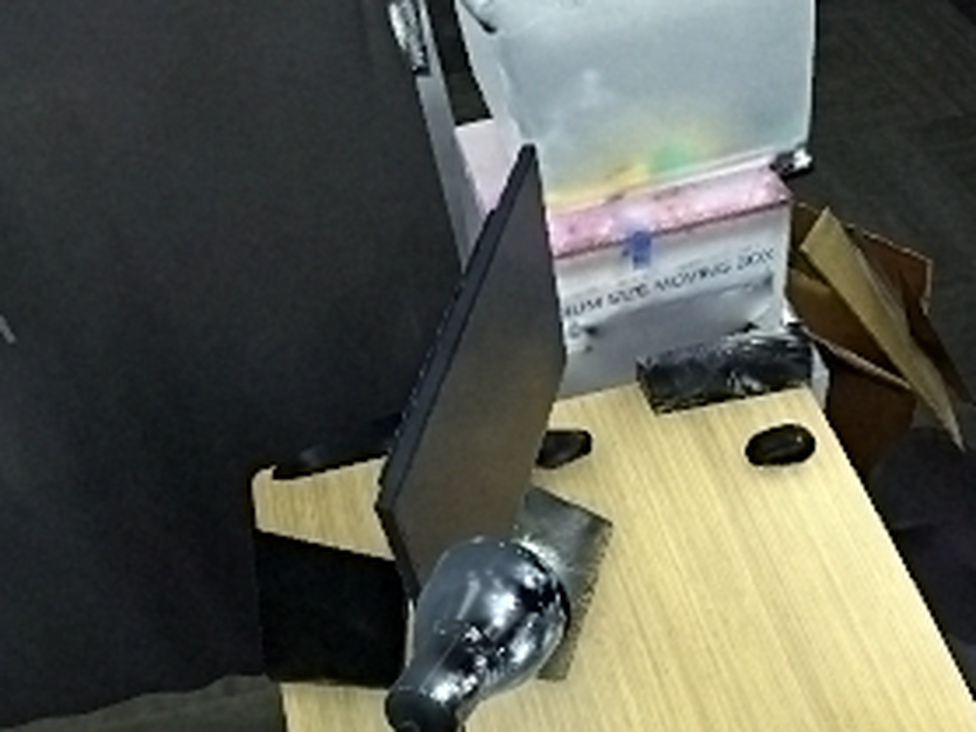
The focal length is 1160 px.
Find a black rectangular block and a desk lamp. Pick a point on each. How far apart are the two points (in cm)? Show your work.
Black rectangular block: pixel (739, 362), depth ≈ 155.4 cm
Desk lamp: pixel (463, 660), depth ≈ 77.8 cm
Offset in the image plane ≈ 39.6 cm
Depth offset = 155.4 - 77.8 = 77.6 cm
Distance = √(offset in the image plane² + depth offset²) = √(39.6² + 77.6²) = 87.1 cm
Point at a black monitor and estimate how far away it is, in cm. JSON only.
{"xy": [512, 387], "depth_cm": 120.9}
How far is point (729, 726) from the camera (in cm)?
123.7
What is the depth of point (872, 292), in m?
1.996
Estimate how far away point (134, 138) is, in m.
1.249
